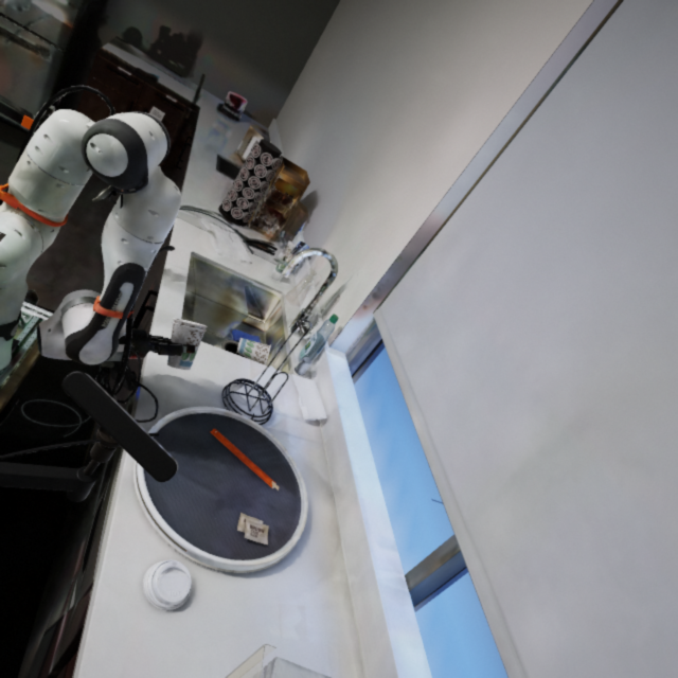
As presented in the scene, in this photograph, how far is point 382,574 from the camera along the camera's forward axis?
119.0 cm

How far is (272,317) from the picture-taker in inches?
88.12

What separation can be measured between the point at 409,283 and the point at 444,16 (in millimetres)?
1243

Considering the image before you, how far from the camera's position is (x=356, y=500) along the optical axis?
1.34 metres

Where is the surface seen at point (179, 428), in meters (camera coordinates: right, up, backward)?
(-0.407, -0.229, -1.276)

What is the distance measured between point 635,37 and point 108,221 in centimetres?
129.7

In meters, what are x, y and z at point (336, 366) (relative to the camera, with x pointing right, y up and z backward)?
(-0.010, -0.097, -1.792)

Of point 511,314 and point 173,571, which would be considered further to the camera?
point 511,314

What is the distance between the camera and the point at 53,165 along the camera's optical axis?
89.1 cm

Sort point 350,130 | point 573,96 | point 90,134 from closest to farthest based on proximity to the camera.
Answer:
point 90,134 → point 573,96 → point 350,130

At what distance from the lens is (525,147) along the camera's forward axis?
1.41 meters

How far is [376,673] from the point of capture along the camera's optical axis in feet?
3.49

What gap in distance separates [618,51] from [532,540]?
118.9 cm

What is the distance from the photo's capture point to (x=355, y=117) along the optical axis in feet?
8.43

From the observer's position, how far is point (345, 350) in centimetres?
188.8

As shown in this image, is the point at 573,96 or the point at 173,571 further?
the point at 573,96

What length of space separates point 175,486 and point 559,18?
160.3cm
